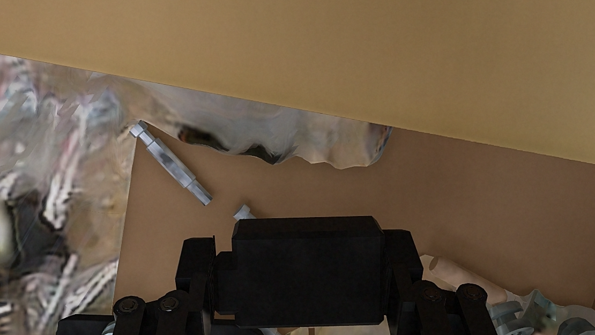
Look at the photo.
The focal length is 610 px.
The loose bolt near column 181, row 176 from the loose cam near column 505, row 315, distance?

I'd say 127 millimetres.

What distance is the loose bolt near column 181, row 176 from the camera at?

217 millimetres or so.

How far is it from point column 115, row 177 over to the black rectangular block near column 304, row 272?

I get 92 millimetres.

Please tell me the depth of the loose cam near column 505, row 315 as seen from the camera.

Around 220 millimetres.

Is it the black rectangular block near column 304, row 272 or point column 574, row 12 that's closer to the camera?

The nearer one is point column 574, row 12.

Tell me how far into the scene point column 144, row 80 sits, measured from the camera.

It's about 90 millimetres away.

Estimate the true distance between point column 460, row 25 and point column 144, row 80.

Somewhere around 46 millimetres.

